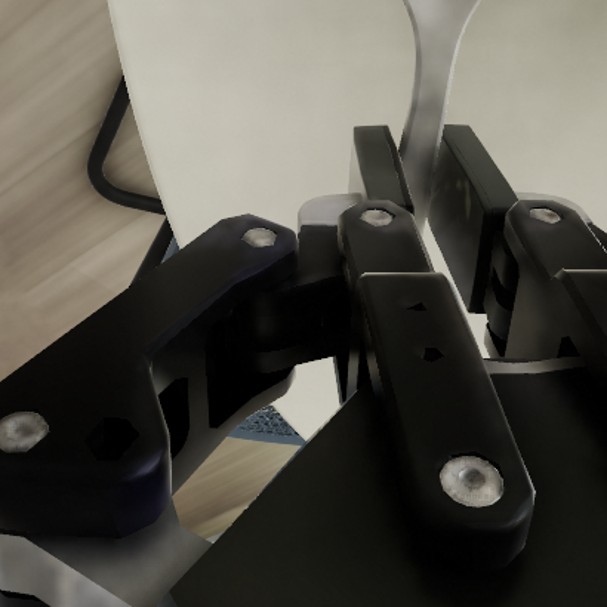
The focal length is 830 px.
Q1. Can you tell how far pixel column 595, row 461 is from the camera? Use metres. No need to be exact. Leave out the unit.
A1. 0.09

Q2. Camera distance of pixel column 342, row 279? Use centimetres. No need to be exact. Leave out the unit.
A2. 13

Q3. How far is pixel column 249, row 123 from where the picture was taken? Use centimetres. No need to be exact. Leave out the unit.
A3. 23

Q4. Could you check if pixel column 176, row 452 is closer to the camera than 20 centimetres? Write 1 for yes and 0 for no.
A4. 1

